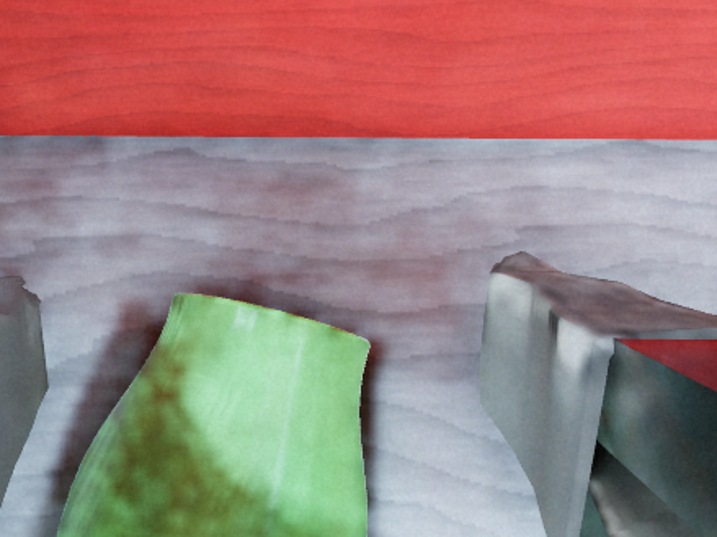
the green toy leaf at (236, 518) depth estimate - 0.10 metres
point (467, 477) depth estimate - 0.11 metres
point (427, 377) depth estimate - 0.12 metres
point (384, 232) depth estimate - 0.12 metres
